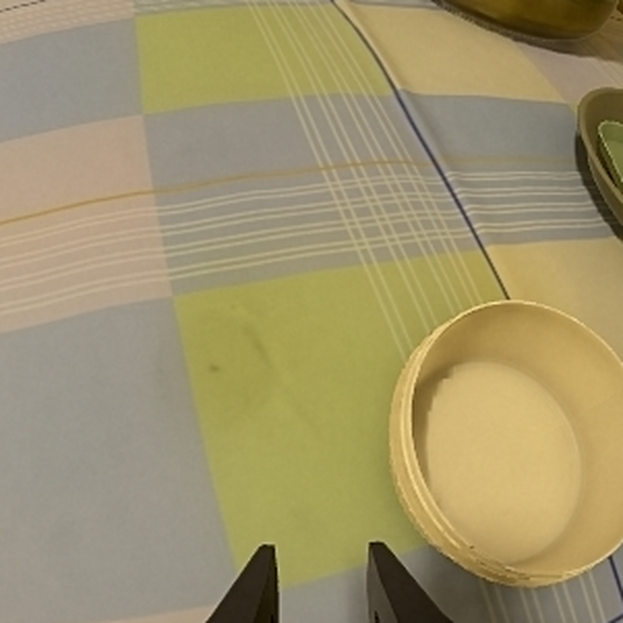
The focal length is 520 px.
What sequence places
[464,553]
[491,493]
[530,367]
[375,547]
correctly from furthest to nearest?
[530,367] → [491,493] → [464,553] → [375,547]

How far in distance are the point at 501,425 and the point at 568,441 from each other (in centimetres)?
3.9

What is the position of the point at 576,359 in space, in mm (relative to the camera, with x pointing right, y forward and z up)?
(125, 221, -20)

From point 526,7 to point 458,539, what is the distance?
1.488 ft

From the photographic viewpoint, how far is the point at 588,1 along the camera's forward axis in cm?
37.9

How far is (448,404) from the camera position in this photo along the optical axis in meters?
0.23

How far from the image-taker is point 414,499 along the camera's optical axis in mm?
175

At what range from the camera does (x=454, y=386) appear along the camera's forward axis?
0.790 ft

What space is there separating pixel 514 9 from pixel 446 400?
38.2cm

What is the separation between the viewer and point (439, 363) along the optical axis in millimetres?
236

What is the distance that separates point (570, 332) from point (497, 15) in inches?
14.06

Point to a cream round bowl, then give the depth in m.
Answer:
[537,392], 0.244 m

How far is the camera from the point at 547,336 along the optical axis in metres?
0.22

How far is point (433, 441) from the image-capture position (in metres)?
0.23

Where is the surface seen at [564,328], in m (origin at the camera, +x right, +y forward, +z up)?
(0.114, 0.215, -0.005)

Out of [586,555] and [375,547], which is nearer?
[375,547]

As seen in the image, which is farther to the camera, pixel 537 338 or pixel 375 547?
pixel 537 338

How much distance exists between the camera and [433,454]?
223mm
